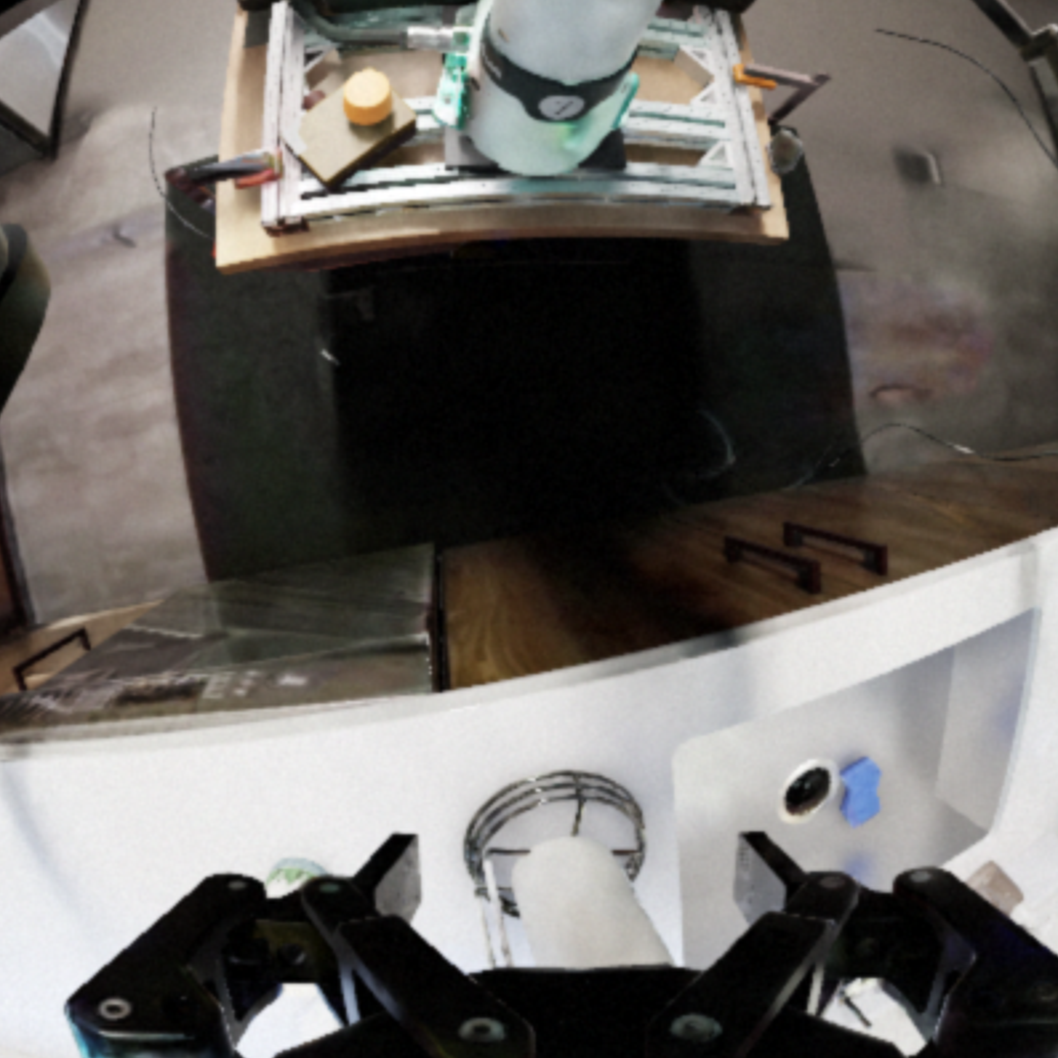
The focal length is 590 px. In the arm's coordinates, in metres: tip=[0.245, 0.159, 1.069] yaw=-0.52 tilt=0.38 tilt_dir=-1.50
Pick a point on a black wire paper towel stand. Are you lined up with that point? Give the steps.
Black wire paper towel stand: pixel (632, 814)
Where the gripper would land: (455, 490)
Offset right in the image ≈ 0.112 m
Offset up in the image ≈ -0.195 m
Image right, in the arm's axes = (cos(yaw), sin(yaw)) = (cos(-0.52), sin(-0.52)) = (0.868, -0.497)
Image up, in the arm's axes = (-sin(yaw), cos(yaw)) = (0.497, 0.868)
Move = offset right × image right + offset up × image up = 0.112 × (0.868, -0.497) + (-0.195) × (0.497, 0.868) = (0.000, -0.225) m
New position = tip + move = (0.245, 0.159) + (0.000, -0.225) = (0.245, -0.066) m
Length of the move = √(0.000² + (-0.225)²) = 0.225 m
Lined up (within 0.02 m)? 0.225 ≥ 0.02, so no
